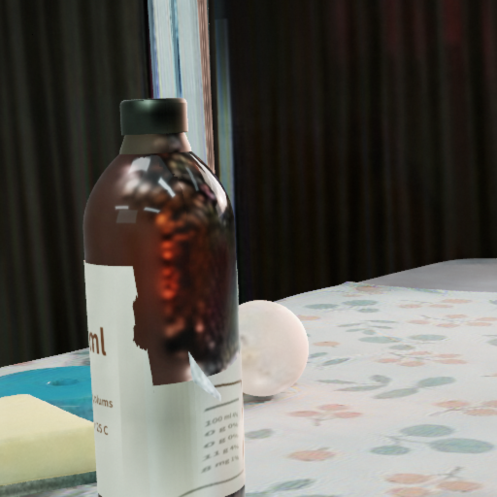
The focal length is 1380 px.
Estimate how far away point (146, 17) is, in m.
1.29
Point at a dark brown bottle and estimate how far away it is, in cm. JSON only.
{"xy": [135, 216], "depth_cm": 55.6}
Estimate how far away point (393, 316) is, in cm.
119.7
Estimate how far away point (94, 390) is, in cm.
58.2
